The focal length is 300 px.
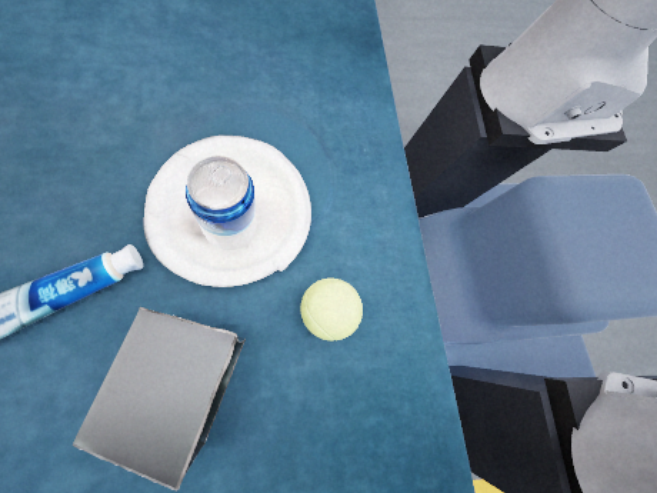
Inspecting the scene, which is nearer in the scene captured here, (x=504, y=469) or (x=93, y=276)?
(x=93, y=276)

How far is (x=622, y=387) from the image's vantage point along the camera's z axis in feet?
1.271

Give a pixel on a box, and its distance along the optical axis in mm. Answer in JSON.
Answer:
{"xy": [133, 432], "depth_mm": 200}

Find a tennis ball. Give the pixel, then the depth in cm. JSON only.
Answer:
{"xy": [343, 315], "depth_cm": 29.7}

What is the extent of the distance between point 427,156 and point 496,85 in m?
0.180

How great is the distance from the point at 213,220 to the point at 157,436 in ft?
0.581

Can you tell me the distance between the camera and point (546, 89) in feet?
1.452

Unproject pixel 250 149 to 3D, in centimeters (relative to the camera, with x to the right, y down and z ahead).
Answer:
(-11.2, -12.8, 38.0)

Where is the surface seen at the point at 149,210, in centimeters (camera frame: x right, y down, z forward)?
(-22.4, -4.3, 32.9)

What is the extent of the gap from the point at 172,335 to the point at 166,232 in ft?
0.508

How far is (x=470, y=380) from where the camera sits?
1.673ft

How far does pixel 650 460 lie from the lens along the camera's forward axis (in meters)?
0.312

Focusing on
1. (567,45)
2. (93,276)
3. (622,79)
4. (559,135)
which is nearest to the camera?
(93,276)

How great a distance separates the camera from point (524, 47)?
1.457 ft

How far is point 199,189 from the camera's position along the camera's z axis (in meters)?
0.254

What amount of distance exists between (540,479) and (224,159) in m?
0.512

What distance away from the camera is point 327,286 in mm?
308

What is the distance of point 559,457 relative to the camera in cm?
37.7

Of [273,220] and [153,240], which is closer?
[153,240]
